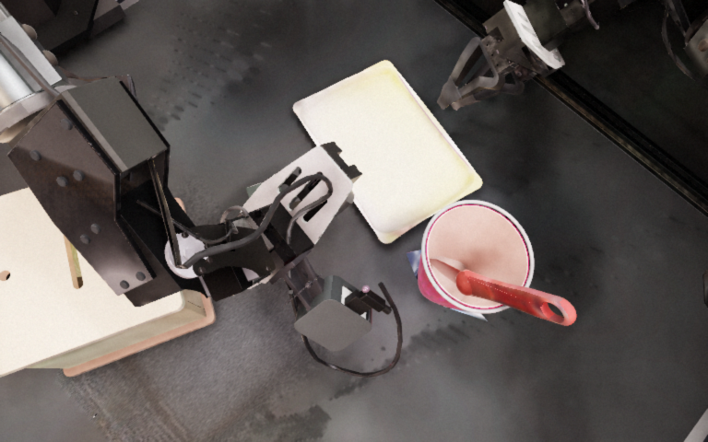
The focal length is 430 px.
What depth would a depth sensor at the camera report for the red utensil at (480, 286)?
36.5 centimetres

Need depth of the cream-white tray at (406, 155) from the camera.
51.6 centimetres

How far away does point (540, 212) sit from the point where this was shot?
50.3 centimetres

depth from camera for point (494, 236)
41.1 centimetres

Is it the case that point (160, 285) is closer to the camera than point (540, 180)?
Yes

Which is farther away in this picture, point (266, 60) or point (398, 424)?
Point (266, 60)

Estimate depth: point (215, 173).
50.2 centimetres

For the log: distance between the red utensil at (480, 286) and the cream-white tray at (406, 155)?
20.6 centimetres

